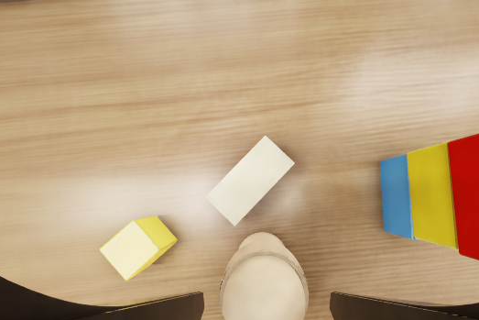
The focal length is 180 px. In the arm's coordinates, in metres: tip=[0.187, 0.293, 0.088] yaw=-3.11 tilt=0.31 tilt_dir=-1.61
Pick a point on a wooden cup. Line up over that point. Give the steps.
Wooden cup: pixel (260, 243)
Spot straight below the gripper: (266, 290)
Error right in the picture ≈ -0.004 m
Error up in the picture ≈ 0.031 m
Picture right, in the arm's axes = (cos(yaw), sin(yaw)) = (cos(-3.11), sin(-3.11)) = (-1.000, -0.032)
Picture up, in the arm's axes = (-sin(yaw), cos(yaw)) = (0.032, -1.000)
Move = error right · picture right + error up · picture up = -0.004 · (-1.000, -0.032) + 0.031 · (0.032, -1.000) = (0.005, -0.031) m
New position = tip + move = (0.187, 0.293) + (0.005, -0.031) = (0.192, 0.262) m
Length of the move = √(0.005² + (-0.031)²) = 0.031 m
Already lined up (within 0.02 m)? 0.031 ≥ 0.02, so no
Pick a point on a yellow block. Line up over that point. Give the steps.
Yellow block: pixel (436, 192)
Spot straight below the gripper: (266, 290)
Error right in the picture ≈ 0.100 m
Error up in the picture ≈ 0.061 m
Picture right, in the arm's axes = (cos(yaw), sin(yaw)) = (cos(-3.11), sin(-3.11)) = (-1.000, -0.032)
Picture up, in the arm's axes = (-sin(yaw), cos(yaw)) = (0.032, -1.000)
Move = error right · picture right + error up · picture up = 0.100 · (-1.000, -0.032) + 0.061 · (0.032, -1.000) = (-0.098, -0.064) m
New position = tip + move = (0.187, 0.293) + (-0.098, -0.064) = (0.089, 0.229) m
Length of the move = √((-0.098)² + (-0.064)²) = 0.117 m
Already lined up (within 0.02 m)? 0.117 ≥ 0.02, so no
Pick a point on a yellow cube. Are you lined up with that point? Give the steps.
Yellow cube: pixel (142, 234)
Spot straight below the gripper: (266, 290)
Error right in the picture ≈ -0.085 m
Error up in the picture ≈ 0.033 m
Picture right, in the arm's axes = (cos(yaw), sin(yaw)) = (cos(-3.11), sin(-3.11)) = (-1.000, -0.032)
Picture up, in the arm's axes = (-sin(yaw), cos(yaw)) = (0.032, -1.000)
Move = error right · picture right + error up · picture up = -0.085 · (-1.000, -0.032) + 0.033 · (0.032, -1.000) = (0.086, -0.030) m
New position = tip + move = (0.187, 0.293) + (0.086, -0.030) = (0.273, 0.263) m
Length of the move = √(0.086² + (-0.030)²) = 0.091 m
Lined up (within 0.02 m)? 0.091 ≥ 0.02, so no
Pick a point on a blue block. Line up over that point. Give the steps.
Blue block: pixel (391, 209)
Spot straight below the gripper: (266, 290)
Error right in the picture ≈ 0.103 m
Error up in the picture ≈ 0.048 m
Picture right, in the arm's axes = (cos(yaw), sin(yaw)) = (cos(-3.11), sin(-3.11)) = (-1.000, -0.032)
Picture up, in the arm's axes = (-sin(yaw), cos(yaw)) = (0.032, -1.000)
Move = error right · picture right + error up · picture up = 0.103 · (-1.000, -0.032) + 0.048 · (0.032, -1.000) = (-0.101, -0.051) m
New position = tip + move = (0.187, 0.293) + (-0.101, -0.051) = (0.086, 0.242) m
Length of the move = √((-0.101)² + (-0.051)²) = 0.113 m
Already lined up (within 0.02 m)? 0.113 ≥ 0.02, so no
